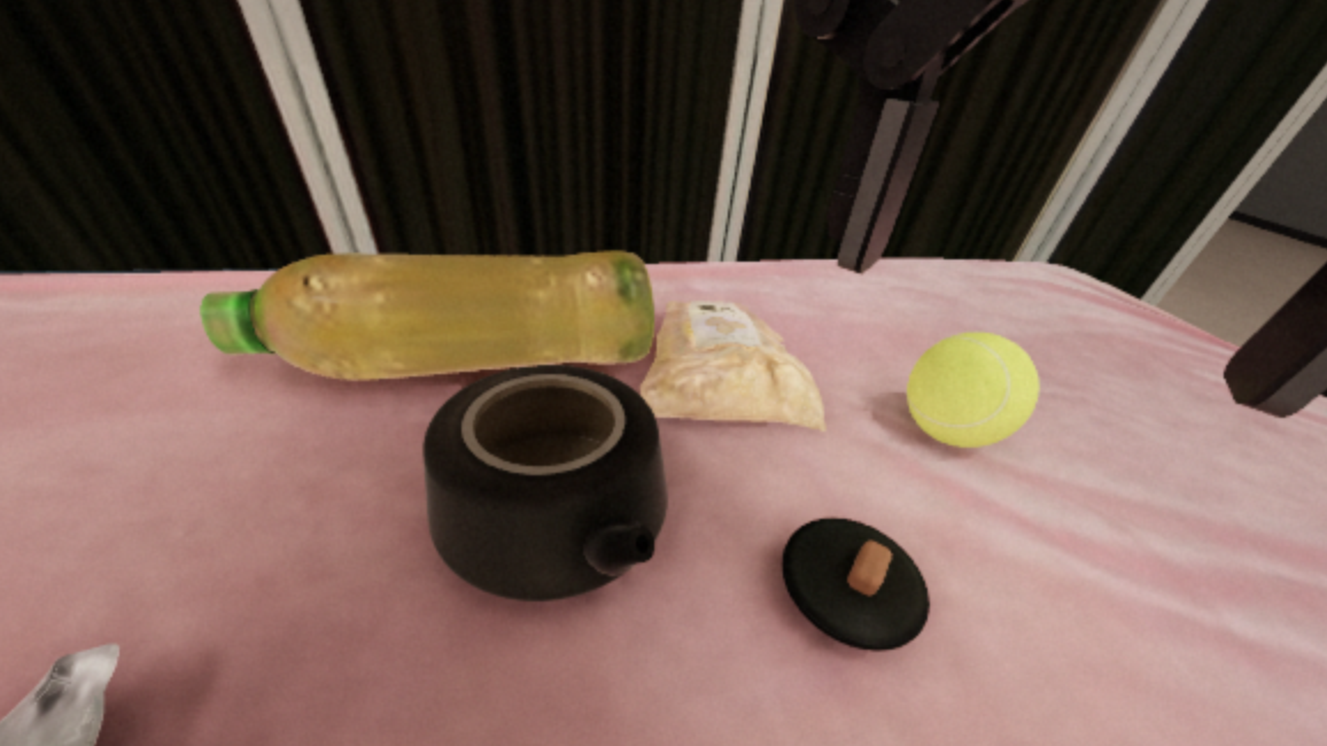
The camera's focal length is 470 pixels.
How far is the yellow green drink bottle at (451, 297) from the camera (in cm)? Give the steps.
Real size ~ 6.0 cm
Edge pixels: (451, 254), (452, 371)
Size in pixels = sqrt((452 - 451)**2 + (371 - 254)**2) = 117 px
Distance from the camera = focal length * real size / size in pixels = 470 * 6.0 / 117 = 24.1 cm
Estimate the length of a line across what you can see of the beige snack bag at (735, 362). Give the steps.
Real size ~ 9.5 cm
Edge pixels: (656, 356), (805, 368)
Size in pixels = sqrt((805 - 656)**2 + (368 - 356)**2) = 149 px
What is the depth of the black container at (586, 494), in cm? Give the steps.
Real size ~ 8.3 cm
Edge pixels: (425, 492), (665, 473)
Size in pixels = sqrt((665 - 425)**2 + (492 - 473)**2) = 241 px
Distance from the camera = focal length * real size / size in pixels = 470 * 8.3 / 241 = 16.2 cm
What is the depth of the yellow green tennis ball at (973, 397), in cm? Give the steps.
Real size ~ 6.3 cm
Edge pixels: (973, 332), (973, 447)
Size in pixels = 447 - 332 = 115 px
Distance from the camera = focal length * real size / size in pixels = 470 * 6.3 / 115 = 25.7 cm
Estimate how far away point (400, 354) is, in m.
0.24
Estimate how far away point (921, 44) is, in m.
0.09
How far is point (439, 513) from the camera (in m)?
0.16
